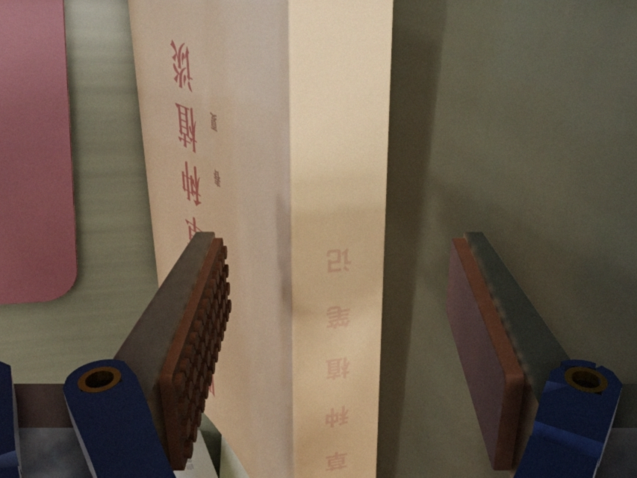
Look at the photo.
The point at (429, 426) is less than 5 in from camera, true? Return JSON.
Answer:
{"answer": false}
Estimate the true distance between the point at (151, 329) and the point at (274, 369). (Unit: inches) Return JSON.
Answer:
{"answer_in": 4.1}
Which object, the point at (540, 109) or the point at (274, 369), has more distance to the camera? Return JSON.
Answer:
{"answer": "point at (274, 369)"}
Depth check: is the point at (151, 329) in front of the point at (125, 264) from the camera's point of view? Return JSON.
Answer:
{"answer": true}
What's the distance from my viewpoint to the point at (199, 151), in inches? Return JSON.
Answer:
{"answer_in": 9.8}
